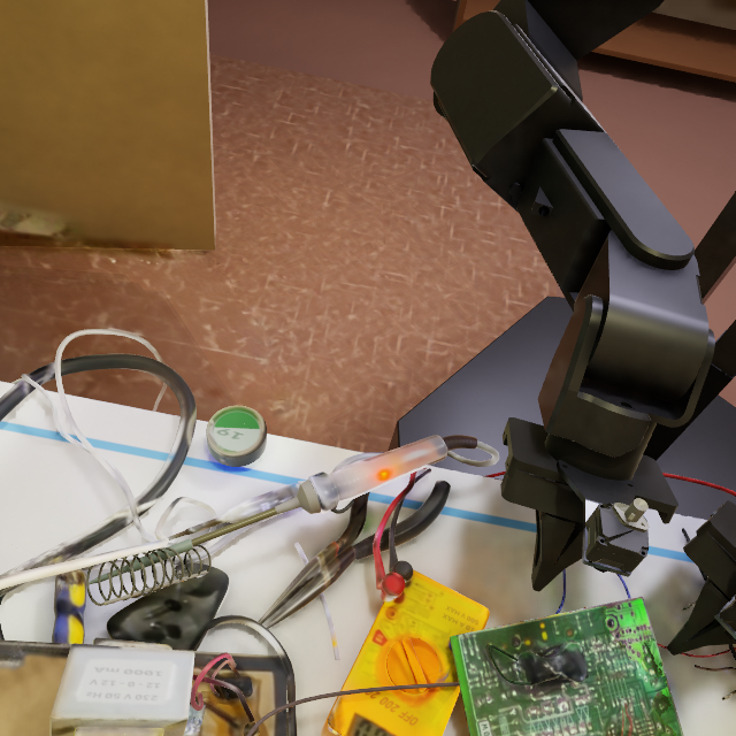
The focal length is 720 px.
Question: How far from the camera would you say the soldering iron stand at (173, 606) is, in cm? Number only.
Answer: 51.9

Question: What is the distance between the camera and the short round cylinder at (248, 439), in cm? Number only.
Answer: 59.5

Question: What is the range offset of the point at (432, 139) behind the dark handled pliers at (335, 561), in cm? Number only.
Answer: 168.4

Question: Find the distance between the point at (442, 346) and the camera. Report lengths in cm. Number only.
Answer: 175.1

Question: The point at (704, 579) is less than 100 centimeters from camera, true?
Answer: Yes.

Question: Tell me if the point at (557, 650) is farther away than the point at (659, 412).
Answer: Yes.

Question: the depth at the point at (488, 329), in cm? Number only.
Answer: 180.5

